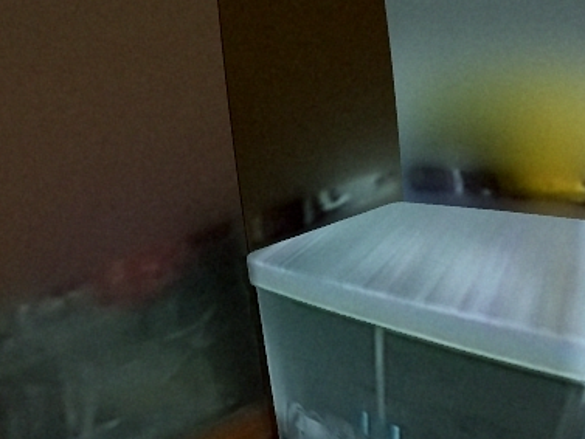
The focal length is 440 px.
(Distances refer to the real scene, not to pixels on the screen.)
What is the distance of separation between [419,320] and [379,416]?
4.43 inches

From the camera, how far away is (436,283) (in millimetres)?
299

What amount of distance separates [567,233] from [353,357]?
24.4 cm

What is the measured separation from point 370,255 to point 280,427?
9.22 inches

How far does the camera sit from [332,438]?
0.388 meters

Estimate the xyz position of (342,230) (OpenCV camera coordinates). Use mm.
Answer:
(54, 12, 475)

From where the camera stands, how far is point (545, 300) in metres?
0.245

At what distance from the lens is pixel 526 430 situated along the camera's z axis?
0.231 metres

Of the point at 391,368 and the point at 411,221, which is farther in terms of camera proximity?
the point at 411,221

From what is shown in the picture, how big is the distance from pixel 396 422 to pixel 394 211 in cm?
28.2

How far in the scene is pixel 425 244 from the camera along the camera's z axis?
0.391 m

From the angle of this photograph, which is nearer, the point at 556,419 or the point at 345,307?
the point at 556,419

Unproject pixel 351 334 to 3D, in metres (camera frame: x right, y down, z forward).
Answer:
(0.047, 0.091, 0.336)

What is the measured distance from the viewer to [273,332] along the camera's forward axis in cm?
41.9

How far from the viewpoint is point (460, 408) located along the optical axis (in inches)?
10.61

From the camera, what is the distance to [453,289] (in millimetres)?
284
